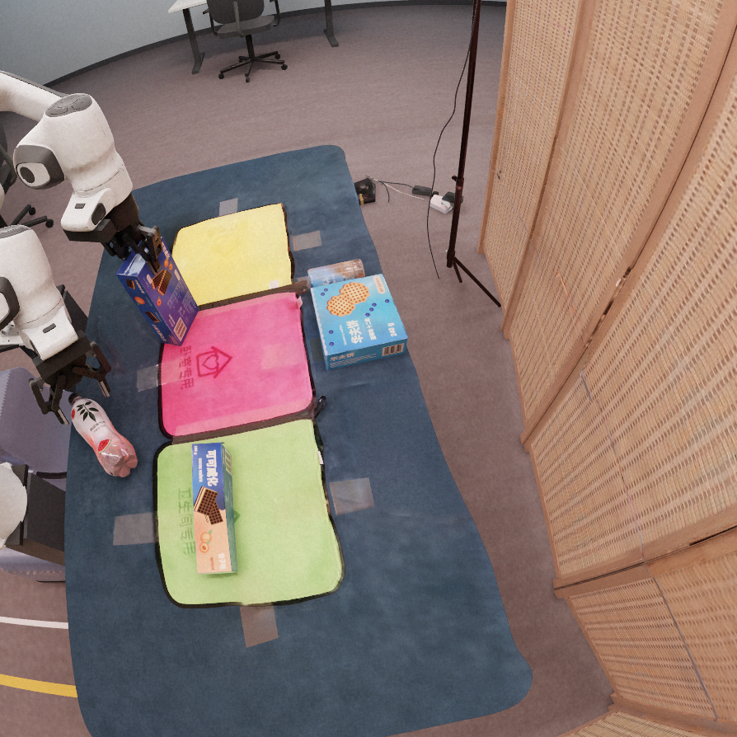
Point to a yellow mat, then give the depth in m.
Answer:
(255, 234), 1.021 m

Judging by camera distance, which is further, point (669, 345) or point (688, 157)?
point (669, 345)

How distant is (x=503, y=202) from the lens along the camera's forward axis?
5.028 feet

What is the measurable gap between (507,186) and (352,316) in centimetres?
100.0

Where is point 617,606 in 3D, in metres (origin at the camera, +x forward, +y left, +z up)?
(0.867, -0.600, -0.589)

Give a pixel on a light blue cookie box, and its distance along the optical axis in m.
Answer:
(354,338), 0.790 m

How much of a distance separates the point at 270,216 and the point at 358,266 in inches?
13.31

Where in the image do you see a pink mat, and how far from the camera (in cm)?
(221,373), 82.0 cm

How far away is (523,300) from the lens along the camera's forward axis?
57.35 inches

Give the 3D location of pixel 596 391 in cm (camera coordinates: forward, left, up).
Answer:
(92.8, -51.9, -5.6)

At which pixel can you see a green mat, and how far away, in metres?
(290,469), 0.719 metres

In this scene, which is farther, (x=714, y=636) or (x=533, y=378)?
(x=533, y=378)

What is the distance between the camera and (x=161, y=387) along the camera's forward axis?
0.81 metres

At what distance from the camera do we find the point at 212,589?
2.018ft

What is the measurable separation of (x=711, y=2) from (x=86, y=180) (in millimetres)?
931

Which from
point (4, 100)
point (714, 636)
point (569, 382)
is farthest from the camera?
point (569, 382)

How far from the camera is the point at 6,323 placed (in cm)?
47.0

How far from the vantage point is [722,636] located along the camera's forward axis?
519mm

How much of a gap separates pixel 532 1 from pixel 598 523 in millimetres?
1407

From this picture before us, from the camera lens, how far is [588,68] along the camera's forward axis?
0.76 meters

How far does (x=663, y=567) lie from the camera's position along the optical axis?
661 mm
